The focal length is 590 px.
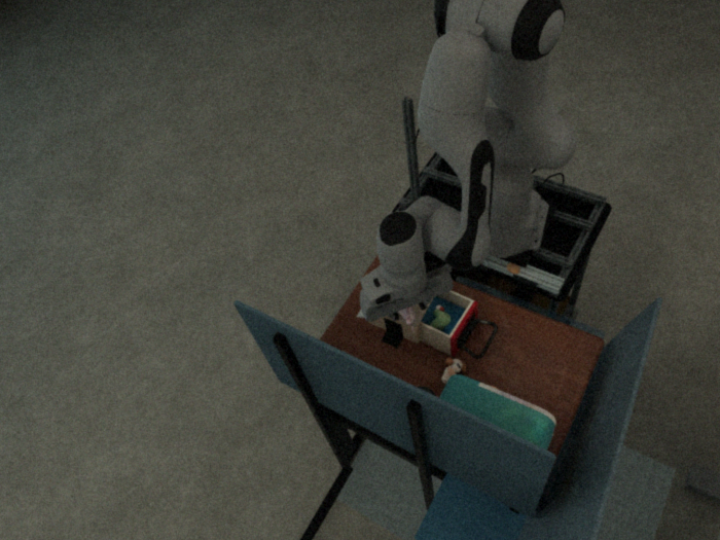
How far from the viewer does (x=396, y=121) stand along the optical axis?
283.2 cm

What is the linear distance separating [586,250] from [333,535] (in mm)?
1120

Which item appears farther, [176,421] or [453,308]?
[176,421]

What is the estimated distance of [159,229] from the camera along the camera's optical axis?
8.682 ft

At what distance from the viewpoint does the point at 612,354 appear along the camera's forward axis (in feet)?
4.431

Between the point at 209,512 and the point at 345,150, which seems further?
the point at 345,150

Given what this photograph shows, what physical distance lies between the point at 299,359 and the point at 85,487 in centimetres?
122.3

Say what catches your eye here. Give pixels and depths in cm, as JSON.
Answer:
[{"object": "open drawer", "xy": [470, 318], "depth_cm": 134.7}]

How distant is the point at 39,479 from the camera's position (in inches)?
80.40

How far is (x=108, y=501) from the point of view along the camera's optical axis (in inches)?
77.35

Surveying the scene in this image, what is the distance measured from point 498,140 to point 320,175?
157.1 cm

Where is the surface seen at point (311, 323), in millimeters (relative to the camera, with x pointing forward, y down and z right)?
(2253, 203, -187)

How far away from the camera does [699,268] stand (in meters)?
2.156

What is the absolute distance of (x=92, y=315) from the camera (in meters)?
2.423

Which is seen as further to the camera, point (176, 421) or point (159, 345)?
point (159, 345)

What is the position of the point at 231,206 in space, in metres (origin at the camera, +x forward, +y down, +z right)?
(2.667, -0.290, -0.581)

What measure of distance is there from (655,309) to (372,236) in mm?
1371

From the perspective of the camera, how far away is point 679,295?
6.912 ft
